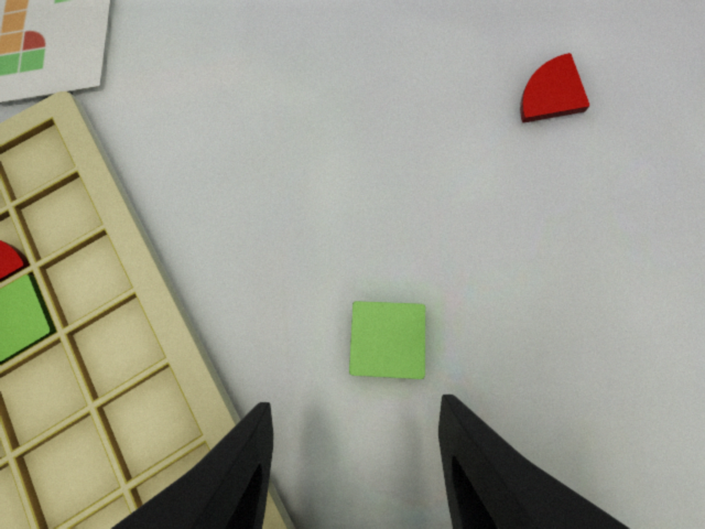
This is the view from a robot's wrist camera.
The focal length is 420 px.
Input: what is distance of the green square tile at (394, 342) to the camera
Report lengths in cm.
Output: 14.1
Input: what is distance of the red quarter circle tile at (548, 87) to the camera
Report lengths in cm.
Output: 16.2
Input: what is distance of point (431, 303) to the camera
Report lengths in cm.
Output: 14.8
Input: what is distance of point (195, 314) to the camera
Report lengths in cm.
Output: 15.3
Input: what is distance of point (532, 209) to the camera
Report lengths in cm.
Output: 15.5
